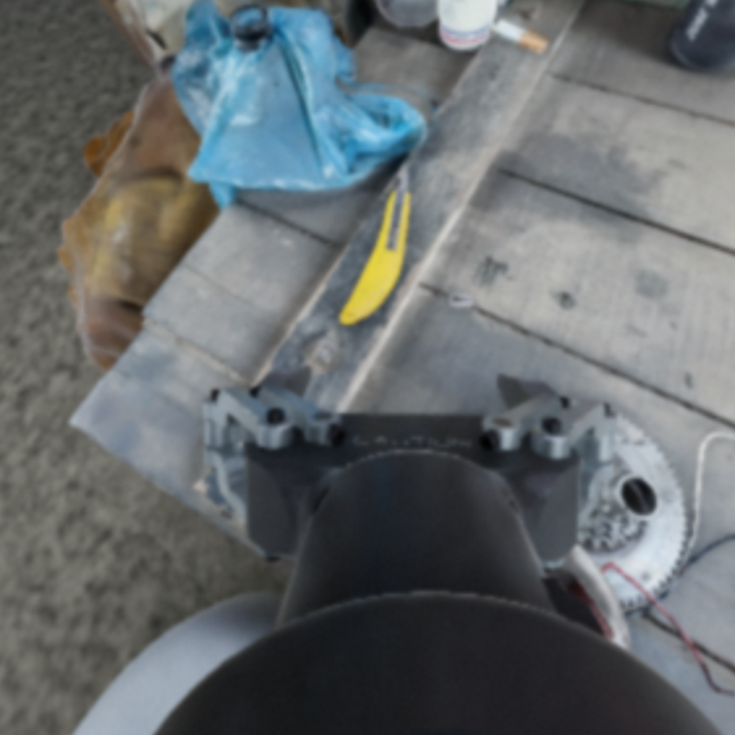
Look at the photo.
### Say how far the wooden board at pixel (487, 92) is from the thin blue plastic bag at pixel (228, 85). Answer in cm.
26.6 cm.

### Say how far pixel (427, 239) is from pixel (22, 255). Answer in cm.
134.0 cm.

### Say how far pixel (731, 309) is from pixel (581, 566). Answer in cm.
22.9 cm.

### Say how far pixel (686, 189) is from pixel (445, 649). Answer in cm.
44.8 cm.

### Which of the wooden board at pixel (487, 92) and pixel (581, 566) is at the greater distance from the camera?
The wooden board at pixel (487, 92).

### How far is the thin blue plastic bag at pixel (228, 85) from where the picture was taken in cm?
36.6 cm.

